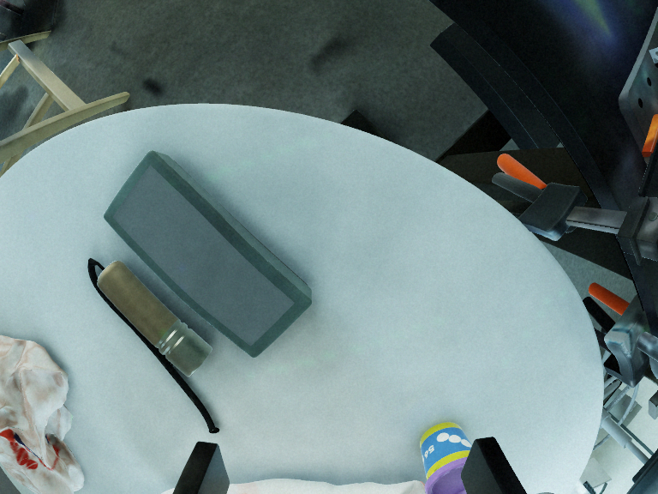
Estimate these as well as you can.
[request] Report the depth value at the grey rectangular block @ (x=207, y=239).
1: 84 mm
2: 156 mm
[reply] 2
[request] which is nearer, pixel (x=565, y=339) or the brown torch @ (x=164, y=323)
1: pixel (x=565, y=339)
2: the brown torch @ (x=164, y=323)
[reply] 2
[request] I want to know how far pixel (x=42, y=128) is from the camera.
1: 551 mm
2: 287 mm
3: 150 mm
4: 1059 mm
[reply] 1
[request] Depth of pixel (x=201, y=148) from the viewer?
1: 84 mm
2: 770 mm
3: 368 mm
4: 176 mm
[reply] 4
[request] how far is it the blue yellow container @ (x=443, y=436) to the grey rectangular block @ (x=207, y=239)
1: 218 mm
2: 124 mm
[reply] 1
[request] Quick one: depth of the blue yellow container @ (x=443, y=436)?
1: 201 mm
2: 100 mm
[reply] 1
